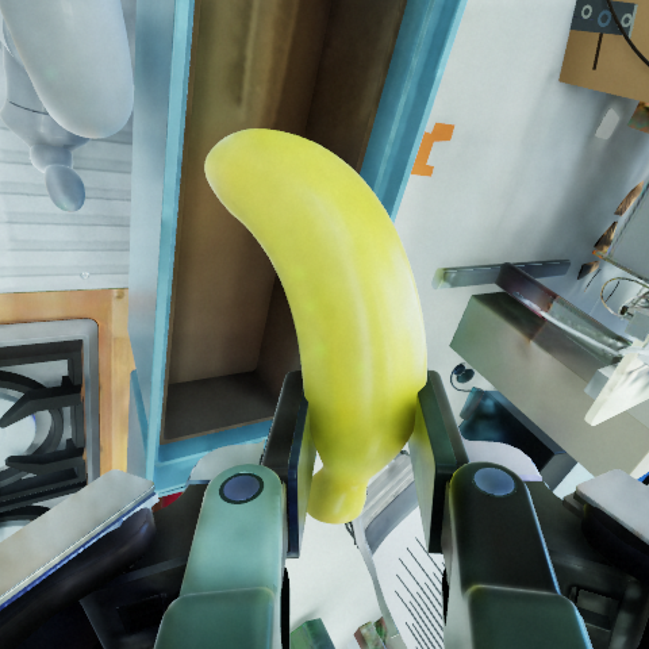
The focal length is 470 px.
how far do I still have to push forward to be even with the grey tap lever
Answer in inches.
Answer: Looks like 5.0 in.
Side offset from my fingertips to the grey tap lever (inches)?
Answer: Roughly 5.6 in left for the grey tap lever.
